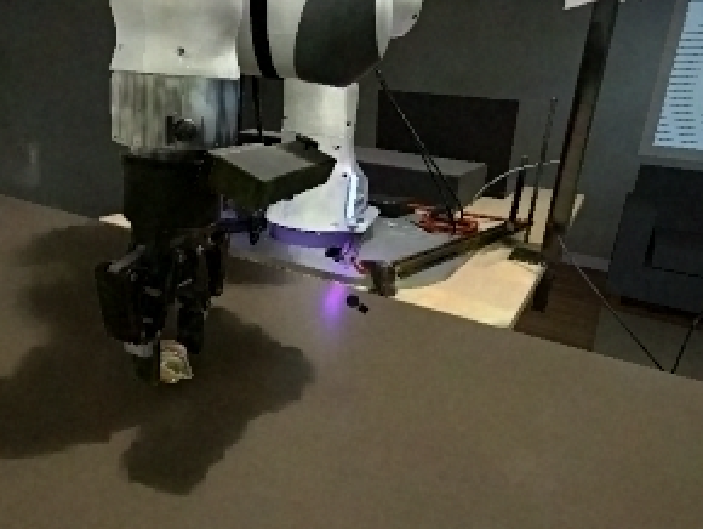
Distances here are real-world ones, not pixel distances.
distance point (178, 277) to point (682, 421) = 42.0 centimeters
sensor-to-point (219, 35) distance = 34.7 centimeters
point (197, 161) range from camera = 36.9 centimeters
